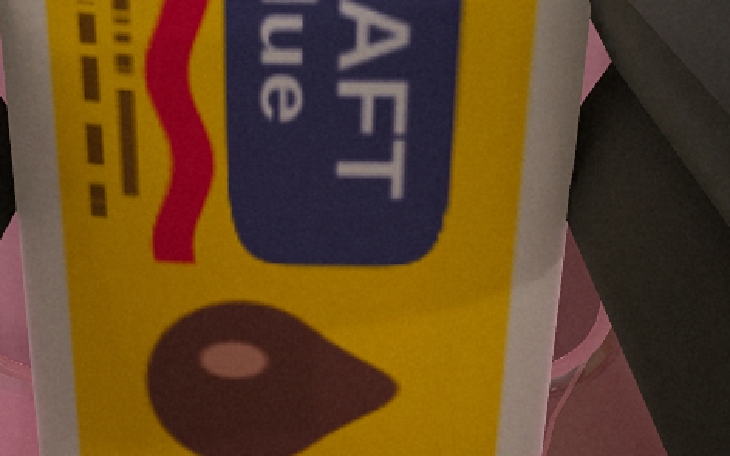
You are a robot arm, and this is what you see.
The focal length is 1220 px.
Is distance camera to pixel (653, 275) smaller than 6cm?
Nope
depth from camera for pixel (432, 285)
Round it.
Roughly 10cm
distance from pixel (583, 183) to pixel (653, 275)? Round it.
Roughly 2cm
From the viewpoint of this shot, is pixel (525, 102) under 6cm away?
Nope
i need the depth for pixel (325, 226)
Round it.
Roughly 9cm
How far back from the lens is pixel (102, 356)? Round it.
Roughly 10cm
